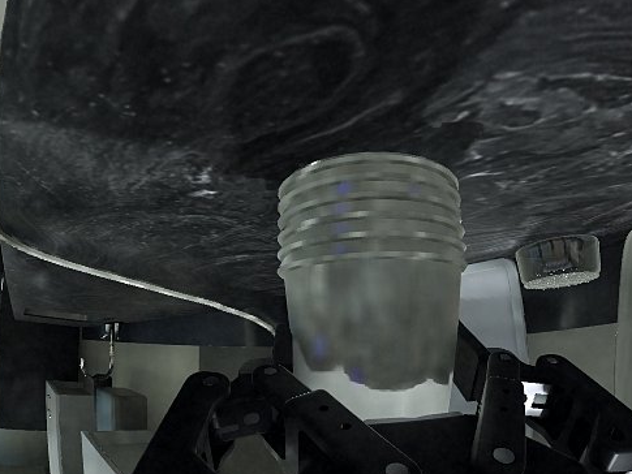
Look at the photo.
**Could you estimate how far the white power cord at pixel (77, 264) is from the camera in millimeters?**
385

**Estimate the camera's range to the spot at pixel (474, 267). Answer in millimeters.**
464

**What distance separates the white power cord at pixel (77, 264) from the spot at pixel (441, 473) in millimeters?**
446

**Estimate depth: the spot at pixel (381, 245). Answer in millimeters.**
122

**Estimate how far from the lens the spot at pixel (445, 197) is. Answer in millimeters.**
135

